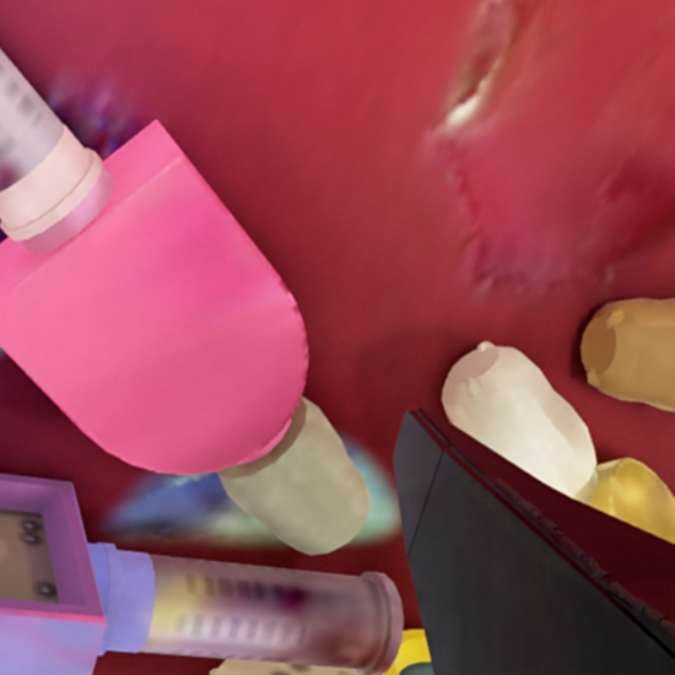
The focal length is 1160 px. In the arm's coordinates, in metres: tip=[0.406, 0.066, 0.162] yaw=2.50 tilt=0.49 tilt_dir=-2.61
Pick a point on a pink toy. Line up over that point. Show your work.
Pink toy: pixel (106, 270)
Going straight down, the gripper lands at: (55, 209)
Error right in the image ≈ 0.009 m
Error up in the image ≈ -0.012 m
Image right, in the arm's axes = (cos(yaw), sin(yaw)) = (cos(2.50), sin(2.50)) = (-0.801, 0.598)
Image up, in the arm's axes = (-sin(yaw), cos(yaw)) = (-0.598, -0.801)
Move = error right × image right + error up × image up = 0.009 × (-0.801, 0.598) + (-0.012) × (-0.598, -0.801) = (0.000, 0.015) m
New position = tip + move = (0.406, 0.066) + (0.000, 0.015) = (0.406, 0.081) m
Distance to move = √(0.000² + 0.015²) = 0.015 m
Lined up before the move (within 0.02 m)? 0.015 < 0.02, so yes
